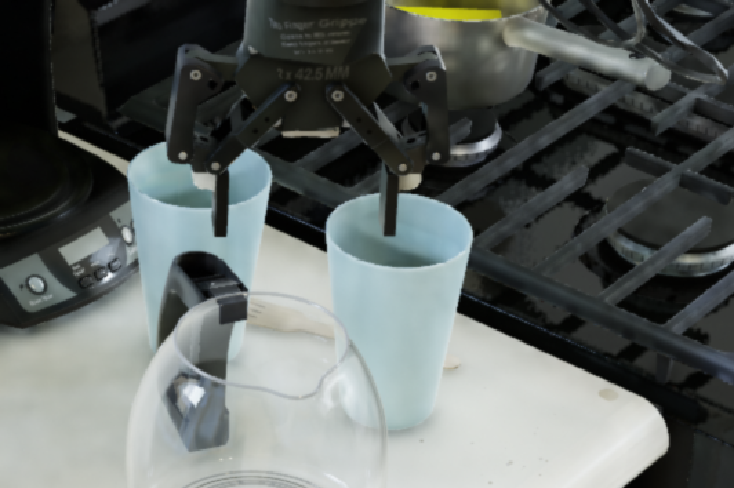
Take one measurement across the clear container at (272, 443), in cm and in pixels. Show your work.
Real size ≈ 14.9 cm
Endpoints: (131, 404), (387, 475)
Size in pixels = √((387 - 131)² + (475 - 404)²) = 266 px
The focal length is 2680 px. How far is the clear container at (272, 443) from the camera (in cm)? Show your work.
Depth = focal length · real size / size in pixels = 2680 · 14.9 / 266 = 150.1 cm
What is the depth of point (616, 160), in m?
2.023
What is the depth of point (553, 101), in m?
2.092
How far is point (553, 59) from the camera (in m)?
2.109
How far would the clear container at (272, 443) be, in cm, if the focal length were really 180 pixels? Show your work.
Depth = focal length · real size / size in pixels = 180 · 14.9 / 266 = 10.1 cm
